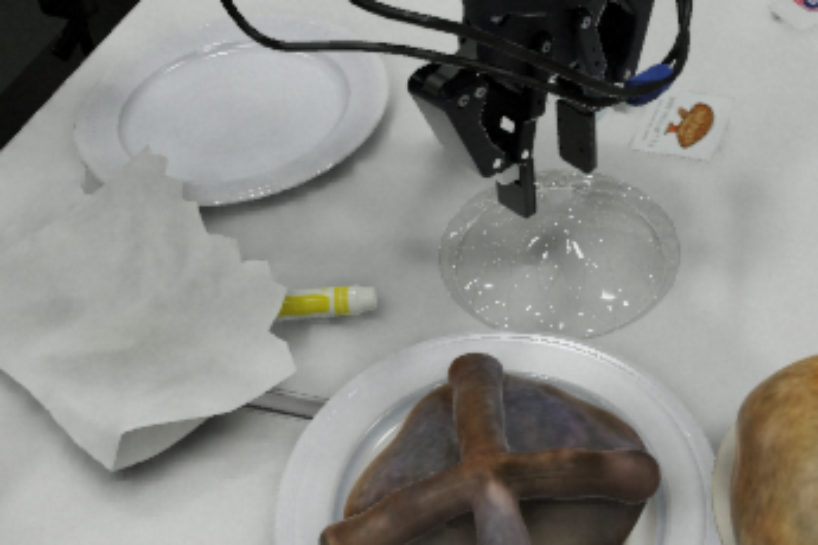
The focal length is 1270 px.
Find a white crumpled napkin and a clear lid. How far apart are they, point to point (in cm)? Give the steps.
White crumpled napkin: pixel (86, 271), depth ≈ 65.3 cm
Clear lid: pixel (586, 290), depth ≈ 61.6 cm
Offset in the image plane ≈ 25.5 cm
Depth offset = 65.3 - 61.6 = 3.7 cm
Distance = sqrt(offset in the image plane^2 + depth offset^2) = sqrt(25.5^2 + 3.7^2) = 25.8 cm
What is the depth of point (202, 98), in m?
0.79
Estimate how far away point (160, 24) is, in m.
0.86
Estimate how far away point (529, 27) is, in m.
0.55
